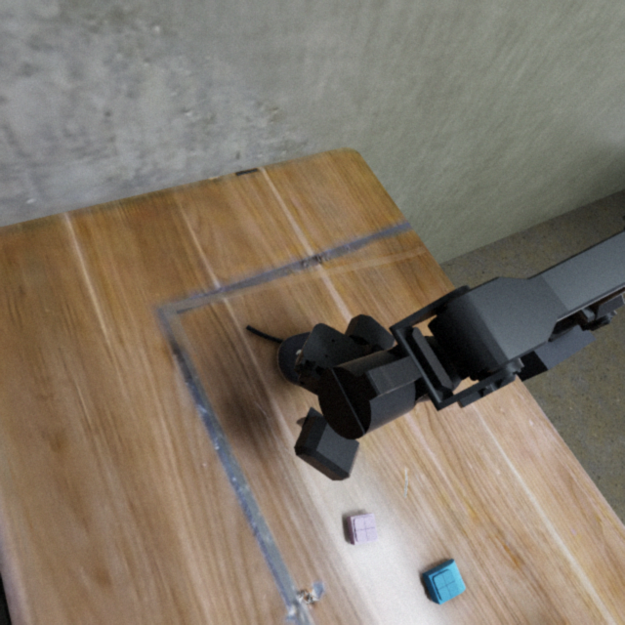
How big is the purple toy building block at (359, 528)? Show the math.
True span ≈ 3.6 cm
Edges: (348, 531), (375, 526)
Span in the image = √((375 - 348)² + (531 - 526)²) = 27 px
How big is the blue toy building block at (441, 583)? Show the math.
True span ≈ 4.4 cm
Edges: (428, 590), (459, 574)
Span in the image = √((459 - 428)² + (590 - 574)²) = 35 px
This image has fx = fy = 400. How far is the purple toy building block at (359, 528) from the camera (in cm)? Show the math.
Depth = focal length · true span / span in the image = 400 · 3.6 / 27 = 53.3 cm
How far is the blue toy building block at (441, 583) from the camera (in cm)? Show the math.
Depth = focal length · true span / span in the image = 400 · 4.4 / 35 = 50.3 cm
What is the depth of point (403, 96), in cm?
79.2
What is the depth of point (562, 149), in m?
1.428
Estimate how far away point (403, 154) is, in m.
0.967
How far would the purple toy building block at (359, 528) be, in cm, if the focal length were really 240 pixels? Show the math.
Depth = focal length · true span / span in the image = 240 · 3.6 / 27 = 32.0 cm
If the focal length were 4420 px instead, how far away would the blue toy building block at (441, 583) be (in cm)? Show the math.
Depth = focal length · true span / span in the image = 4420 · 4.4 / 35 = 555.7 cm
